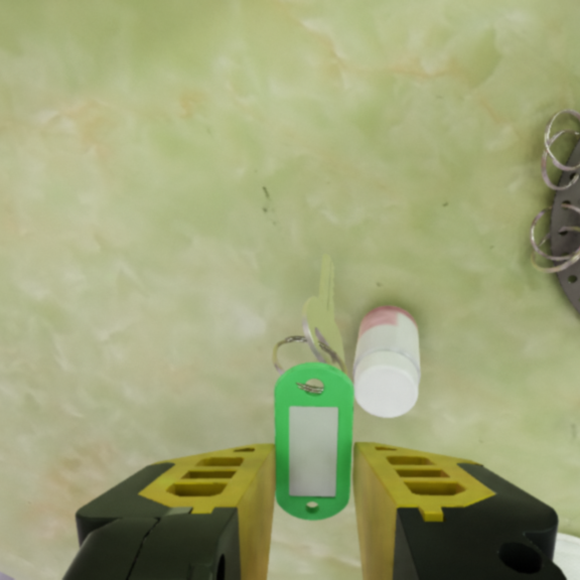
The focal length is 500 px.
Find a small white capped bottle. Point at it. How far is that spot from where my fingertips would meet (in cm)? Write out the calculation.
Where the fingertips would meet: at (313, 459), depth: about 14.4 cm
Small white capped bottle: at (397, 338), depth: about 21.0 cm
Forward = object depth - fingertip depth = 21.0 - 14.4 = 6.6 cm
Right of the fingertips: about 3.6 cm
Down from the fingertips: about -2.8 cm
Straight-line distance = sqrt(forward^2 + right^2 + down^2) = sqrt(6.6^2 + 3.6^2 + (-2.8)^2) = 8.0 cm
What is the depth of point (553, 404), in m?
0.248
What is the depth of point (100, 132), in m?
0.228
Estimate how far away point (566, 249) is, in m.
0.211
